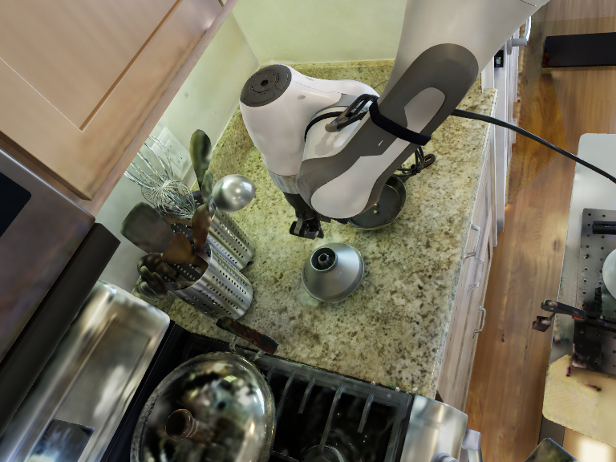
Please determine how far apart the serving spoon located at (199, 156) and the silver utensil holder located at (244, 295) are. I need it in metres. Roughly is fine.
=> 0.31 meters
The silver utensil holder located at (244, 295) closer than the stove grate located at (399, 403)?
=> no
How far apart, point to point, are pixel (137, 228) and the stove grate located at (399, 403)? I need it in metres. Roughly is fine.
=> 0.56 meters
